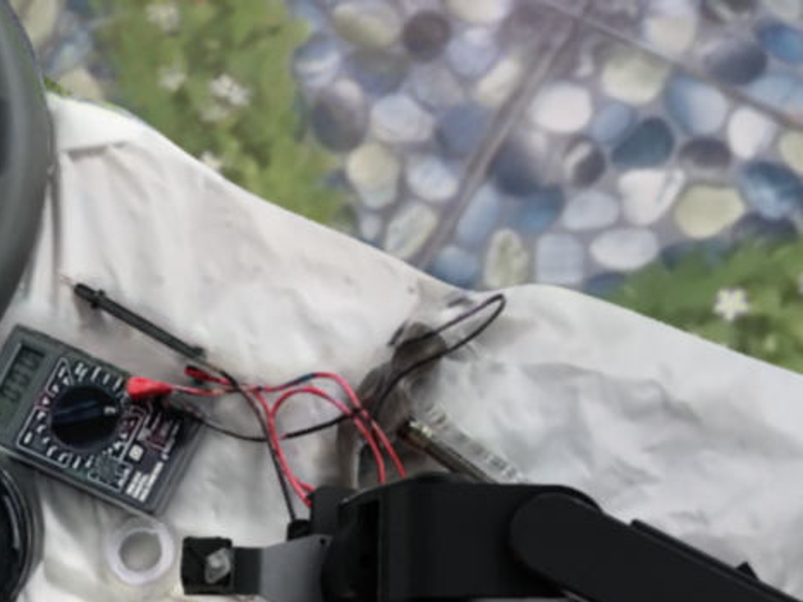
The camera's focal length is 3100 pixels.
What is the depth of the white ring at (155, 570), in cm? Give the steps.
Real size ≈ 3.8 cm
Edge pixels: (140, 518), (140, 584)
Size in pixels = 584 - 518 = 66 px
Distance from the camera = focal length × real size / size in pixels = 3100 × 3.8 / 66 = 178.5 cm
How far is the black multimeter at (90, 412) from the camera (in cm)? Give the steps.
Real size ≈ 7.2 cm
Edge pixels: (60, 478), (113, 365)
Size in pixels = √((113 - 60)² + (478 - 365)²) = 125 px
Distance from the camera = focal length × real size / size in pixels = 3100 × 7.2 / 125 = 178.6 cm
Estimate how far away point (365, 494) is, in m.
1.560
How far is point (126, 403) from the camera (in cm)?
177.4
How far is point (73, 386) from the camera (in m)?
1.781
